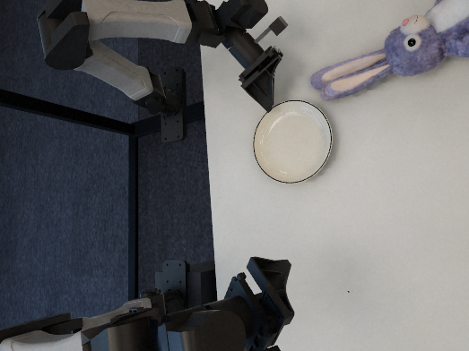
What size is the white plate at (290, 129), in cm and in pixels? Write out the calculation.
True span ≈ 18.5 cm
Edge pixels: (262, 171), (322, 111)
Apparent span = √((322 - 262)² + (171 - 111)²) = 85 px
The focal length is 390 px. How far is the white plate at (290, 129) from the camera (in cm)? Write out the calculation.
Depth = focal length · true span / apparent span = 390 · 18.5 / 85 = 84.9 cm
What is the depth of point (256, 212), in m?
0.902
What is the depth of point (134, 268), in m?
1.904
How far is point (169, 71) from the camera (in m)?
1.052
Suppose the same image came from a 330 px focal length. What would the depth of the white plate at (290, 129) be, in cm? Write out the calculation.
Depth = focal length · true span / apparent span = 330 · 18.5 / 85 = 71.8 cm
